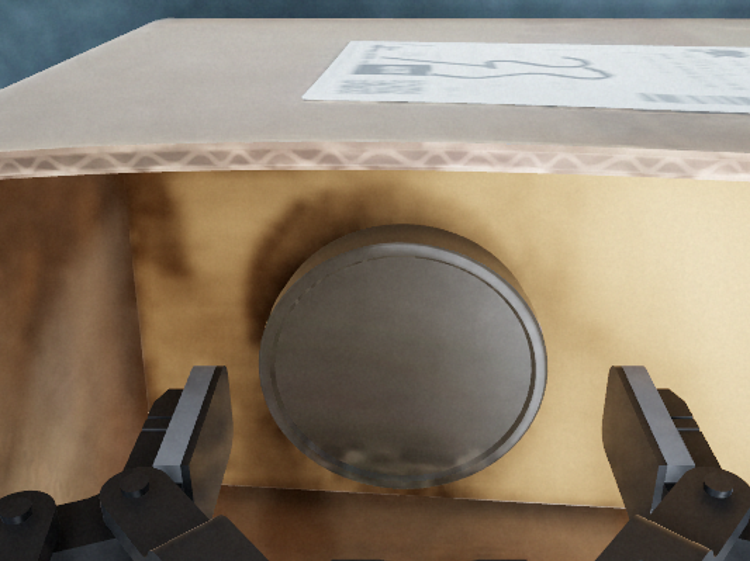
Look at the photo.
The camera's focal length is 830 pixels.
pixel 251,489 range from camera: 0.25 meters
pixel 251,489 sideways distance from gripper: 0.05 meters to the left
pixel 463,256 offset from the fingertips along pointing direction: 0.01 meters
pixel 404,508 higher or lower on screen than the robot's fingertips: lower
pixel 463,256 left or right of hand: right
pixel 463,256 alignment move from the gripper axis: 0.01 meters to the right, 0.03 meters up
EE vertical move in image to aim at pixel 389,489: down
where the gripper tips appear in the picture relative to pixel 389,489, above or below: above
